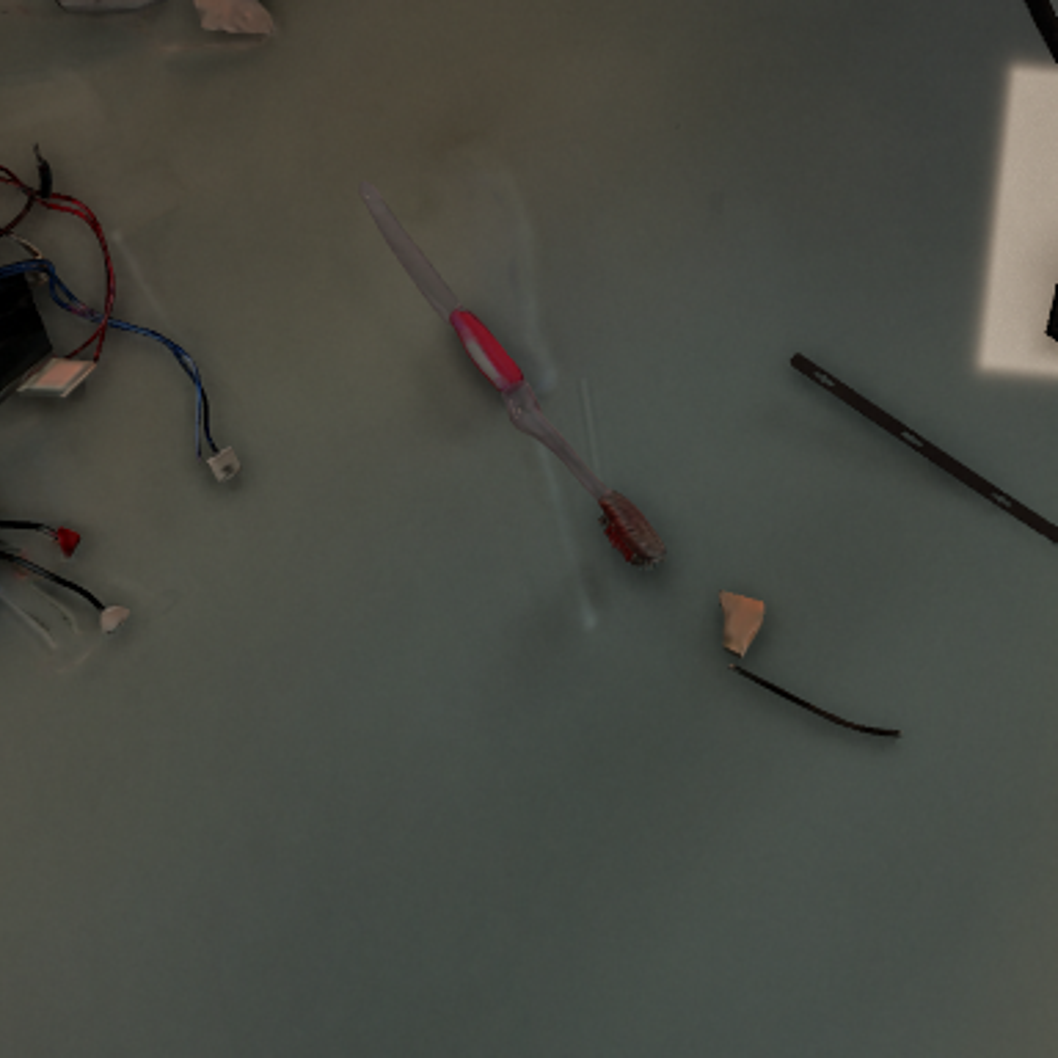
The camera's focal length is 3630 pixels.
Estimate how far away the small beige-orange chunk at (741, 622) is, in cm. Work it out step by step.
Real span ≈ 2.4 cm
Edge pixels: (741, 595), (741, 658)
Span in the image = 658 - 595 = 63 px
Depth = focal length * real span / span in the image = 3630 * 2.4 / 63 = 138.3 cm
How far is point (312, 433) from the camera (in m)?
1.37
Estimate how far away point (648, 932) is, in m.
1.29
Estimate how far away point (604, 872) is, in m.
1.30
